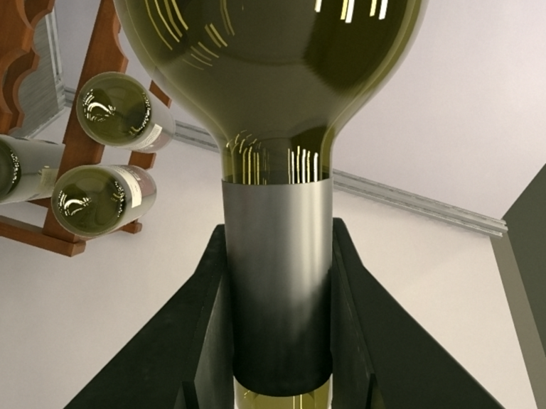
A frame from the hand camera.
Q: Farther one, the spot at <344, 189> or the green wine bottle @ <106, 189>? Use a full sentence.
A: Out of the spot at <344, 189> and the green wine bottle @ <106, 189>, the one further from the camera is the spot at <344, 189>.
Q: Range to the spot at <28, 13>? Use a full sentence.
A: Looking through the camera, the spot at <28, 13> is about 0.661 m away.
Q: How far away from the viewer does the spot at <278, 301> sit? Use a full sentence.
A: The spot at <278, 301> has a depth from the camera of 0.104 m.
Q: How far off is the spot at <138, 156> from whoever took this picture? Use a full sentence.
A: Along the camera's viewing axis, the spot at <138, 156> is 0.672 m out.
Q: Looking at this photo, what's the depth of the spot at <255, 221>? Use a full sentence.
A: The scene depth at the spot at <255, 221> is 0.100 m.
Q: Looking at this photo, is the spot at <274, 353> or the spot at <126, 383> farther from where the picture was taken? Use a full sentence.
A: Of the spot at <274, 353> and the spot at <126, 383>, the one farther from the camera is the spot at <274, 353>.
